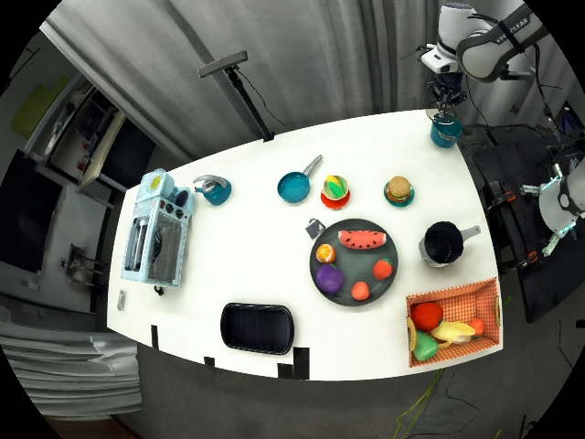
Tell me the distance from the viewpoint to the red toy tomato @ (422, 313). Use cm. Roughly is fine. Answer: 43 centimetres
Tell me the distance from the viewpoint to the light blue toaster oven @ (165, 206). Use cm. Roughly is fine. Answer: 72 centimetres
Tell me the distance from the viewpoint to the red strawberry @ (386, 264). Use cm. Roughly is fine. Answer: 53 centimetres
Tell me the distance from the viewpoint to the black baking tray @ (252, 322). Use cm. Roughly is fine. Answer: 64 centimetres
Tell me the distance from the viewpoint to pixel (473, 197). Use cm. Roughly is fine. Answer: 54 centimetres
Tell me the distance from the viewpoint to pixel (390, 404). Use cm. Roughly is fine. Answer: 92 centimetres
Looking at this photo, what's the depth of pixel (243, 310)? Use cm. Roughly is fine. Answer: 66 centimetres
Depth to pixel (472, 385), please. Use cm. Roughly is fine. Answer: 76 centimetres
